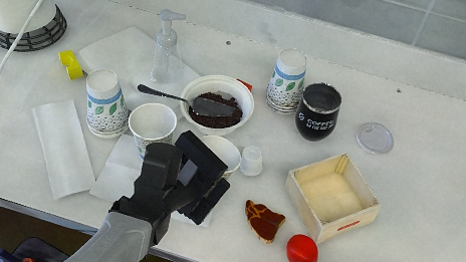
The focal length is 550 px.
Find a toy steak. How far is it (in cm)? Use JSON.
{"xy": [259, 226], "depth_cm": 102.7}
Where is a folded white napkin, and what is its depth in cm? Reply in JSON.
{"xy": [56, 133], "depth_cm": 111.2}
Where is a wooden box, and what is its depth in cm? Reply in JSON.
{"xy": [343, 196], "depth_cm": 110.0}
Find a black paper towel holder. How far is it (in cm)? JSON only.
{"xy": [44, 40], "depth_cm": 124.9}
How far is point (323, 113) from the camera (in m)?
1.093
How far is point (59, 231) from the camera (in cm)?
109.0
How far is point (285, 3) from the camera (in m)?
1.268
